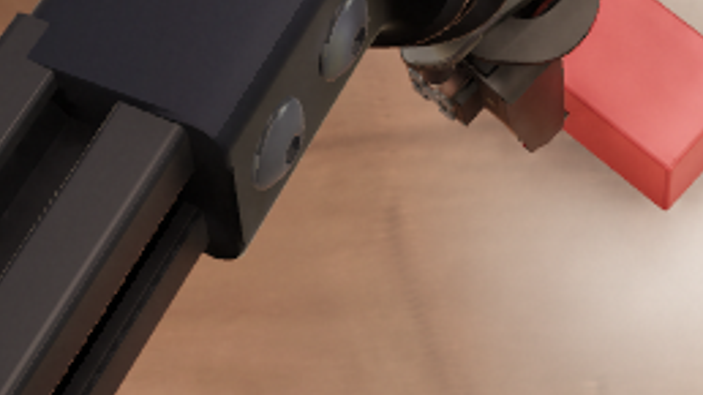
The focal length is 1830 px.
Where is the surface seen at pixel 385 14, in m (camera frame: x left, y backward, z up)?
(-0.003, -0.185, 0.018)

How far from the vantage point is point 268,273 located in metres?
0.419

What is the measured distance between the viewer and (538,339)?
1.331ft

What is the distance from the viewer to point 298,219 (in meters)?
0.422

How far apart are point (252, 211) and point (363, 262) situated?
0.248 meters

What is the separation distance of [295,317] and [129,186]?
0.262 m

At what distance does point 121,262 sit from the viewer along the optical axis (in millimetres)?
155

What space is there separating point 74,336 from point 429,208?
271 mm

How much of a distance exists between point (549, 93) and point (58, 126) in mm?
195

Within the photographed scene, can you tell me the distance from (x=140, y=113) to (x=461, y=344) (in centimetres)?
25.6

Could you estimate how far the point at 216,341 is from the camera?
41.5 cm

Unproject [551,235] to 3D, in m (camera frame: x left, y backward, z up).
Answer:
(-0.045, -0.413, -0.009)

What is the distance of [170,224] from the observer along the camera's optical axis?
0.550 feet

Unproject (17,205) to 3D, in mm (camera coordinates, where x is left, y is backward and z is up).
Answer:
(29, -161, -1)

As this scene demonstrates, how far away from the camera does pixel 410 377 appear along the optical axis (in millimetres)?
407

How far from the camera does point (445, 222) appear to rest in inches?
16.43

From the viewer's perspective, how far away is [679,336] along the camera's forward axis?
40.2cm
